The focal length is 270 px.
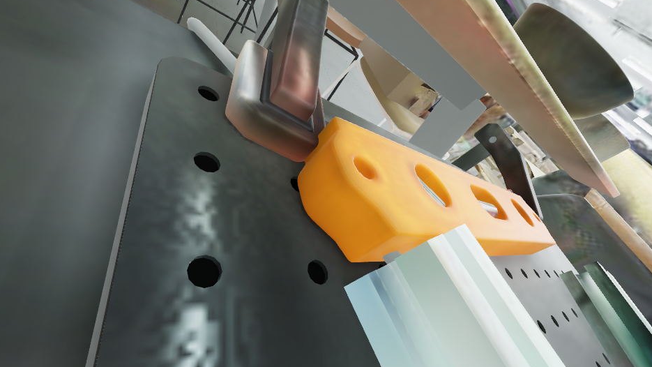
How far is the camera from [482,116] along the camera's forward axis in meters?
1.135

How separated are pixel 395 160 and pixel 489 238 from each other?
49 millimetres

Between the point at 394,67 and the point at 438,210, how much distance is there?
938mm

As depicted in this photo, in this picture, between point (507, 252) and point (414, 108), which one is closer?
point (507, 252)

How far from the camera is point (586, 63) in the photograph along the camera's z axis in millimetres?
284

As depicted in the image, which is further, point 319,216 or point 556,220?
point 556,220

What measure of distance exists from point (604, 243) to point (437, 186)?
0.752m

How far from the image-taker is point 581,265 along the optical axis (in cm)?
55.4

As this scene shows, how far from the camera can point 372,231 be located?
65 mm

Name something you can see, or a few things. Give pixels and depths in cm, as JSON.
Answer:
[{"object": "spirit level", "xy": [415, 206], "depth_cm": 7.6}]

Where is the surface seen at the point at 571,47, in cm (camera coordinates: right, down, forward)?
(26.4, -14.5, 28.6)

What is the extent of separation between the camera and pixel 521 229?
13.9cm

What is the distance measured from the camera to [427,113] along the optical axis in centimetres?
103.5

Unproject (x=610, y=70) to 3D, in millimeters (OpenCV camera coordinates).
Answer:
(298, -117, 278)

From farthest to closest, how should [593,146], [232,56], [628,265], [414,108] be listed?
[414,108]
[628,265]
[593,146]
[232,56]

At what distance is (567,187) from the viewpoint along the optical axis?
68.6 centimetres

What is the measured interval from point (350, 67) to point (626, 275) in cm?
101.5

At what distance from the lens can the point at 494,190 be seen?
152 millimetres
